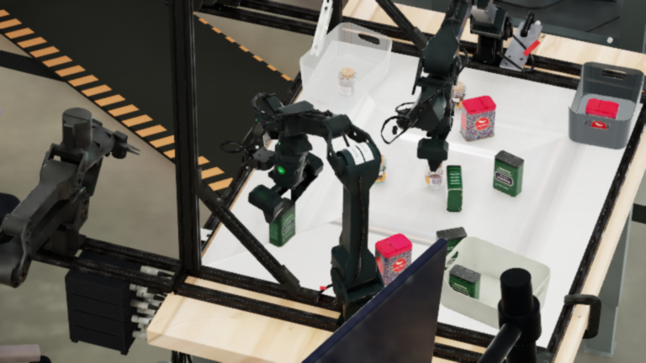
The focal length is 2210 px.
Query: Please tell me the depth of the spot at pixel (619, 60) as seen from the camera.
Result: Roughly 16.1 feet from the viewpoint.
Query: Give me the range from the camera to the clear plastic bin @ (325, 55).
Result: That's 15.9 feet.
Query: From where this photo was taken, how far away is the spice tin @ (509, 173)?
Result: The camera is 14.8 feet from the spice tin @ (509, 173).
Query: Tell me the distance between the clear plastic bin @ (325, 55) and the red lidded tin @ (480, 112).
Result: Estimated: 1.4 feet.
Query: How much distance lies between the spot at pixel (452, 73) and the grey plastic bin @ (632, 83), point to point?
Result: They're about 1.9 feet apart.
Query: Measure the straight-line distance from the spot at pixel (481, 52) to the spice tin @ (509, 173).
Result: Around 1.5 feet.
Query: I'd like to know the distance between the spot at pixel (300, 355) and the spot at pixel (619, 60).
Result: ~3.9 feet
